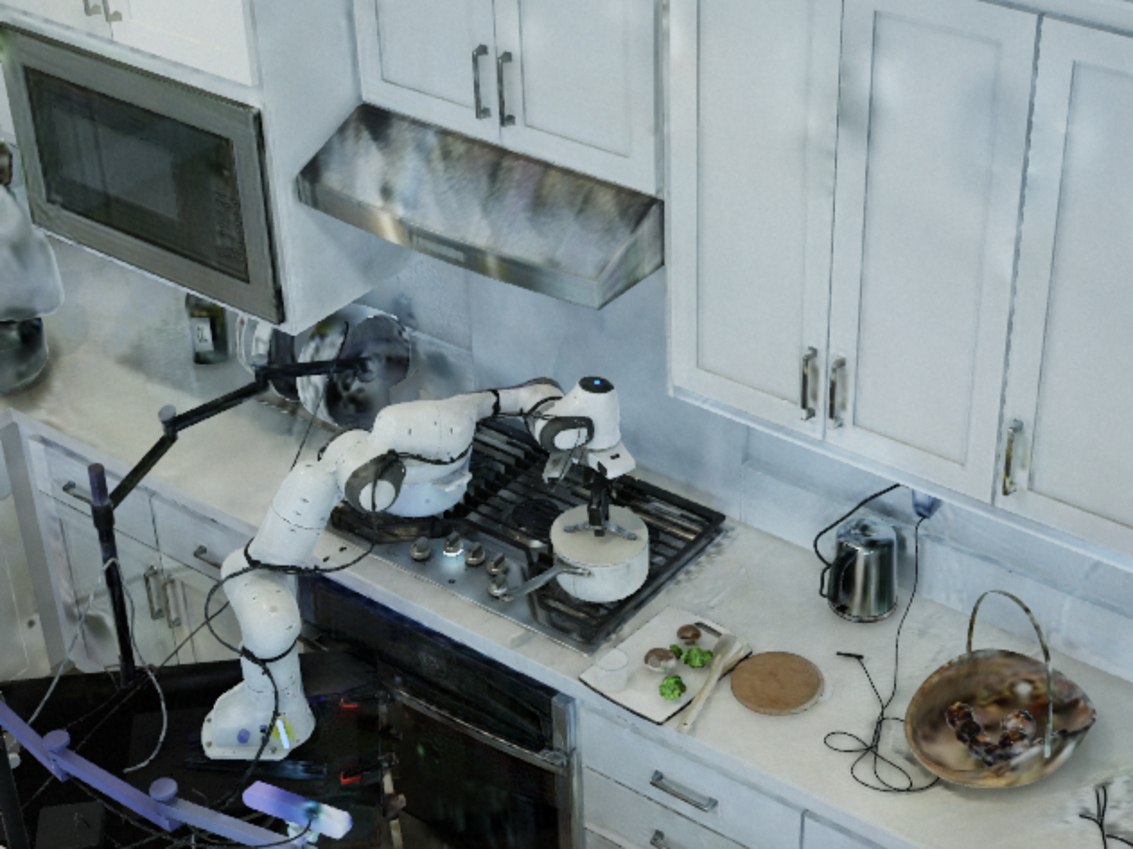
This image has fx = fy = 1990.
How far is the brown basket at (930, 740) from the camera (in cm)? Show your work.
Physical span ≈ 31.1 cm
Edge pixels: (955, 782), (1046, 646)
Span in pixels = √((1046 − 955)² + (782 − 646)²) = 164 px
Distance from the camera = focal length × physical span / span in pixels = 1990 × 31.1 / 164 = 377.4 cm
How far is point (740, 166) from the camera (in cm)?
360.0
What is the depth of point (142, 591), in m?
4.892
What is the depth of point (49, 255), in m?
4.831
